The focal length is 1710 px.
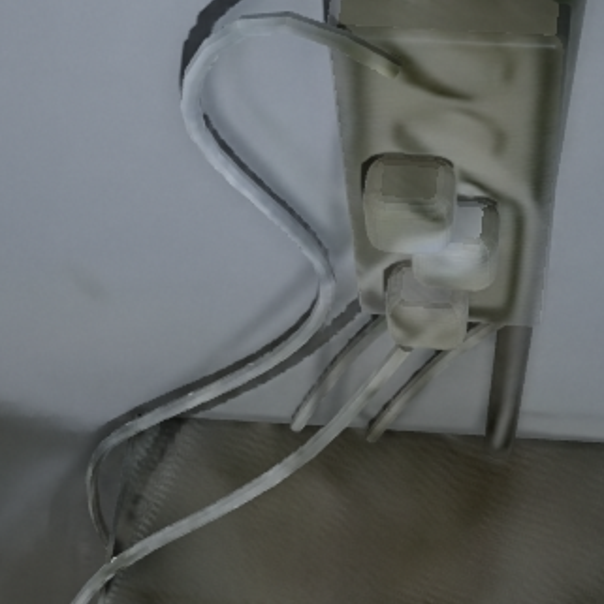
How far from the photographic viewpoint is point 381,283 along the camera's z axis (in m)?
0.659

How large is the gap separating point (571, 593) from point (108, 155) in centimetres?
33.0

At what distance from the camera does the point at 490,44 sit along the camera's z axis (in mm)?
512

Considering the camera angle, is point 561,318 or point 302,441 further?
point 302,441

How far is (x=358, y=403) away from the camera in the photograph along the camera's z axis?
0.681 m

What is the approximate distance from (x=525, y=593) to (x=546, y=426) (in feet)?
0.269

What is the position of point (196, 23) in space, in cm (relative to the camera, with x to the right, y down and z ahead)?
(-3.5, -9.1, 55.9)

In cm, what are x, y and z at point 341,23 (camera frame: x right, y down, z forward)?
(1.2, -8.4, 51.8)

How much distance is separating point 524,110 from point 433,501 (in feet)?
1.116

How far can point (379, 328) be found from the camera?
734mm

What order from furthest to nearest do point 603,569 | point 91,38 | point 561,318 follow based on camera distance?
1. point 603,569
2. point 561,318
3. point 91,38

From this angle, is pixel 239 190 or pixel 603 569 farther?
pixel 603 569

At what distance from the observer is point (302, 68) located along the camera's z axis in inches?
22.75

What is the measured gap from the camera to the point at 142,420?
844 millimetres

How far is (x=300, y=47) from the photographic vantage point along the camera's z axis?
56.7 centimetres

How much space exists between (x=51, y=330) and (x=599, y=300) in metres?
0.250

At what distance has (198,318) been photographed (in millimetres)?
761

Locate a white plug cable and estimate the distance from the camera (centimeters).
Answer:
[422,320], 62.9 centimeters
